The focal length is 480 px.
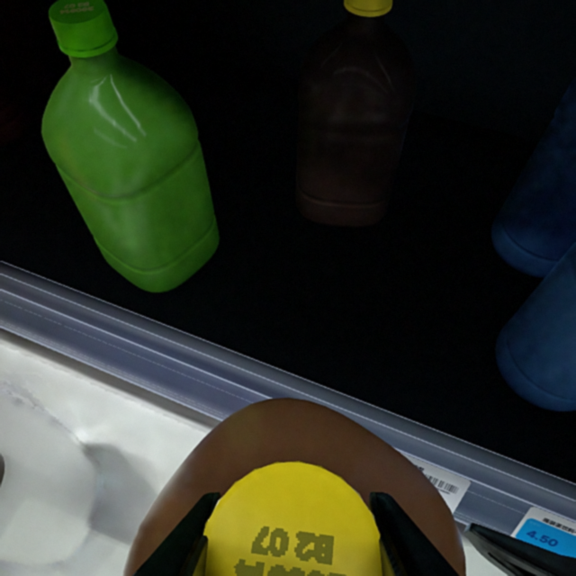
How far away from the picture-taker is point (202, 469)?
0.127 m

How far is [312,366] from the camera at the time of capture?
37.7cm

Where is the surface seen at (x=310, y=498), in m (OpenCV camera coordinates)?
(0.004, 0.035, 0.078)

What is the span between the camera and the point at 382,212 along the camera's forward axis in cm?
43.4

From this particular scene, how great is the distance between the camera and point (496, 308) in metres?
0.406

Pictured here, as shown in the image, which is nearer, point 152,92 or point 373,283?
point 152,92

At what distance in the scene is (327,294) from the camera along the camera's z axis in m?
0.413

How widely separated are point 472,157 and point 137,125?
363 millimetres

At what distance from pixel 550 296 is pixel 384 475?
8.85 inches

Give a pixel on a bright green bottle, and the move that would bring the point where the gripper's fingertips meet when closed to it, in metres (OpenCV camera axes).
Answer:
(112, 105), offset (-0.104, -0.153, 0.184)

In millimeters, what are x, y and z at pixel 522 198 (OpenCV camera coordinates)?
(186, -71, 379)

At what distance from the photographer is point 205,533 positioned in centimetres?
7.6

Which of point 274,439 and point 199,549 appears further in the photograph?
point 274,439

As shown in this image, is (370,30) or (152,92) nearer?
(152,92)

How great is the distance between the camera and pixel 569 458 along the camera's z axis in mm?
340

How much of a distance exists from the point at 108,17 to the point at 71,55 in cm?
2.9

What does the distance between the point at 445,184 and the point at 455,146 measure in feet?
0.198

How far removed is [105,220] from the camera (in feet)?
1.088
